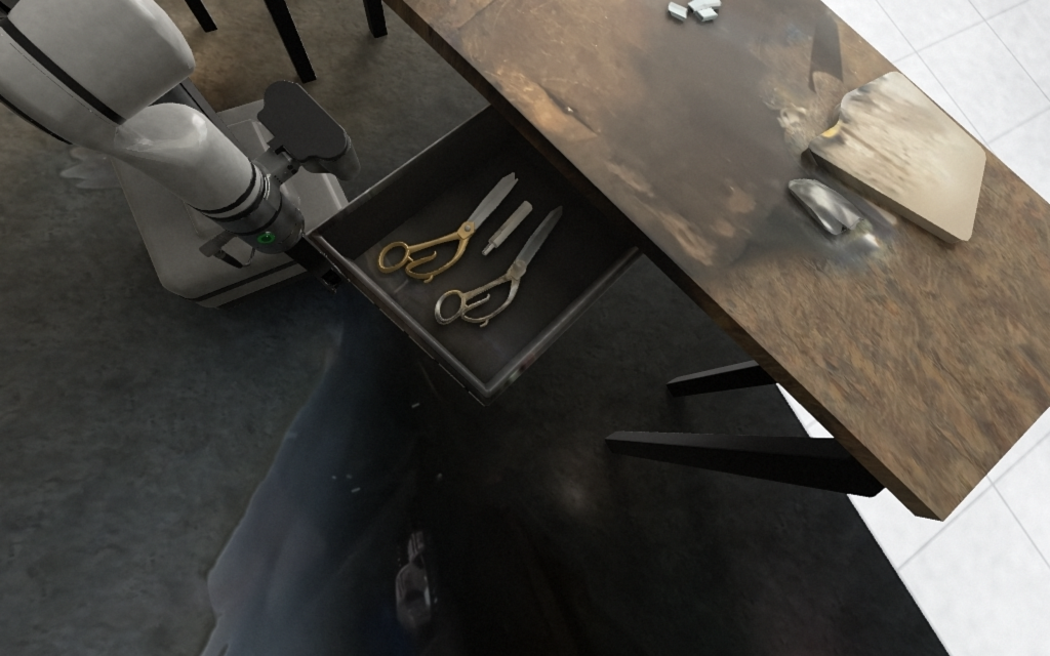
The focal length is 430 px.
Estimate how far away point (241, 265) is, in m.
0.413
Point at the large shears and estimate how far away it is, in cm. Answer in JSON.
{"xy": [510, 181], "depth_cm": 70.8}
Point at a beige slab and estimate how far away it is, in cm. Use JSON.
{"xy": [875, 121], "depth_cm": 65.1}
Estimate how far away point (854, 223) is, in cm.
61.5
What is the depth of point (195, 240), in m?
1.190
